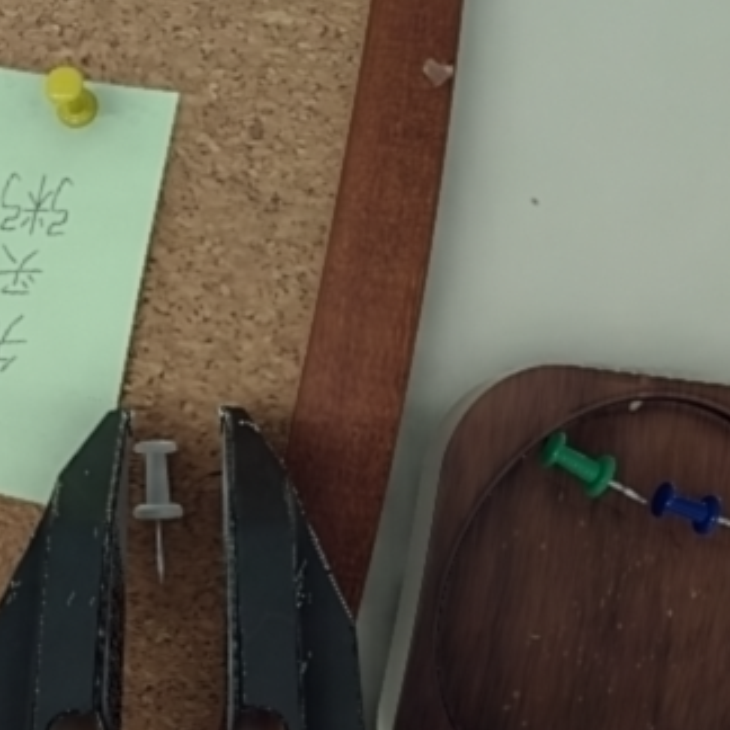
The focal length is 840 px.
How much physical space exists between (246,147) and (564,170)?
6.9cm

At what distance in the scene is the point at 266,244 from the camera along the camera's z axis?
0.475 ft

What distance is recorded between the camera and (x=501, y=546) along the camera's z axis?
0.152 meters

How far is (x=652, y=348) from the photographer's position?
0.173 metres

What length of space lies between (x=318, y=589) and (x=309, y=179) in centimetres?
7.4

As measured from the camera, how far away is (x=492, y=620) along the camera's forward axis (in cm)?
15.0

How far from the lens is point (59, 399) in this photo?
0.136 m

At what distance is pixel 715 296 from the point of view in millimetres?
177

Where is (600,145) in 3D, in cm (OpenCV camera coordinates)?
(5.2, -4.5, 17.4)

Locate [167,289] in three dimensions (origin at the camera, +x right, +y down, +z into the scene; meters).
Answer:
(-0.034, -0.013, 0.141)

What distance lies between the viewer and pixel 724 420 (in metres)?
0.162

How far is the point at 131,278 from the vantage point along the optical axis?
0.138m

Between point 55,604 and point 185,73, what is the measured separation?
98 mm

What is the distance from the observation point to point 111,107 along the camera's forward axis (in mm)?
141

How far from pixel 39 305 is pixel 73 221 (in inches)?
0.62

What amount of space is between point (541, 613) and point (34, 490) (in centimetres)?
9.4

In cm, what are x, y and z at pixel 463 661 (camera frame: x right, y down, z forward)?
(1.9, 5.4, 14.9)
